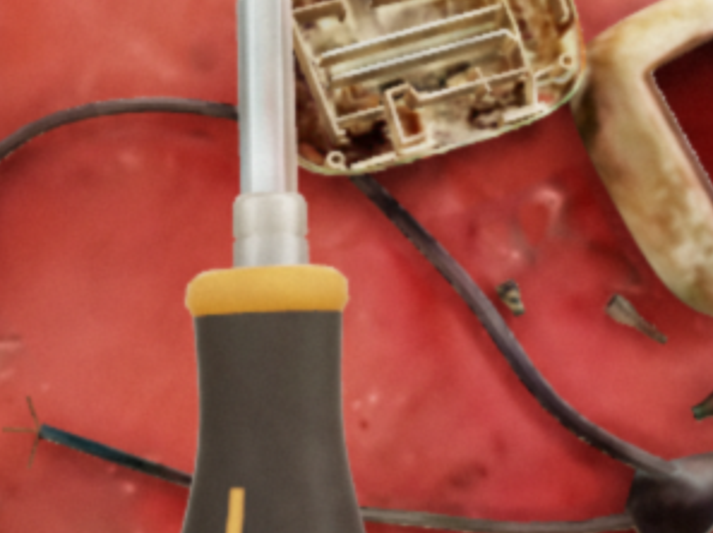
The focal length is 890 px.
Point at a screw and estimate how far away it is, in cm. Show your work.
Location: (618, 310)
Edge pixels: (606, 300), (667, 340)
Apparent size = sqrt((667 - 606)**2 + (340 - 300)**2) = 73 px
Physical size ~ 1.9 cm
Distance = focal length * physical size / apparent size = 890 * 1.9 / 73 = 23.2 cm
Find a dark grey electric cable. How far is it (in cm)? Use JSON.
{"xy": [680, 517], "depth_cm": 22.0}
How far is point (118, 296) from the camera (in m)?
0.229
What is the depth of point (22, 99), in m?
0.234
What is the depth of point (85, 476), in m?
0.223
